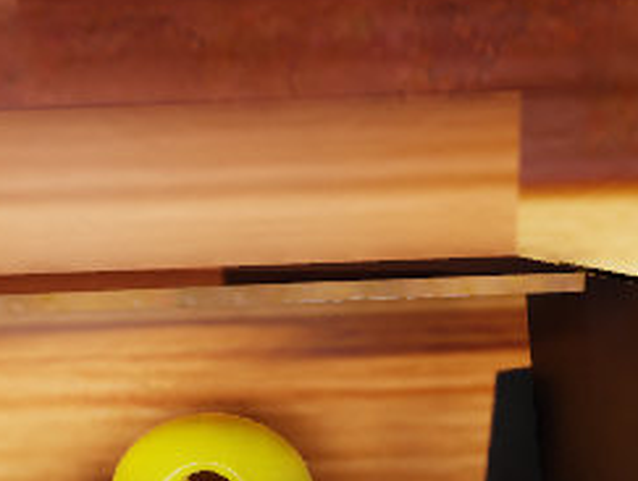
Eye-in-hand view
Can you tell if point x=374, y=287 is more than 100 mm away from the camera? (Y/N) N
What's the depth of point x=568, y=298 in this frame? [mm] 89 mm
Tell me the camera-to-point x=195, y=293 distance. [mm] 73 mm
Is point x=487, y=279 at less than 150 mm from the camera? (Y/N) Y
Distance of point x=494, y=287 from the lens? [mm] 79 mm
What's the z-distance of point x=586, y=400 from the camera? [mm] 88 mm
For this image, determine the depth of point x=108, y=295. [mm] 71 mm
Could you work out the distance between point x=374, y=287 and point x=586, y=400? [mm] 37 mm
